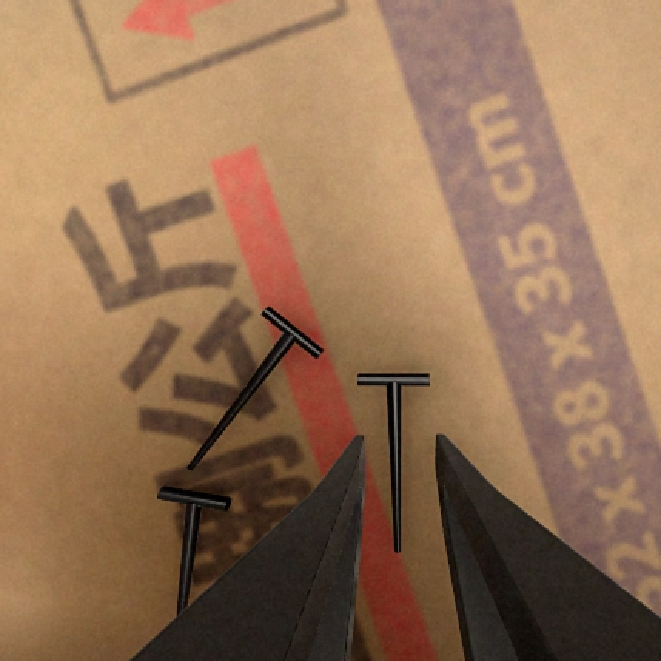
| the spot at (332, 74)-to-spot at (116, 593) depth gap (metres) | 0.062 |
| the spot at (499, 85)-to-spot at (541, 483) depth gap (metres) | 0.026 |
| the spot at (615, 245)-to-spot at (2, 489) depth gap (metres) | 0.077 |
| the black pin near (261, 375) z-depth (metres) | 0.126 |
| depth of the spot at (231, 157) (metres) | 0.118 |
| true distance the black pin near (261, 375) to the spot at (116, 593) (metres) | 0.116 |
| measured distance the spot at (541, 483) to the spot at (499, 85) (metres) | 0.159 |
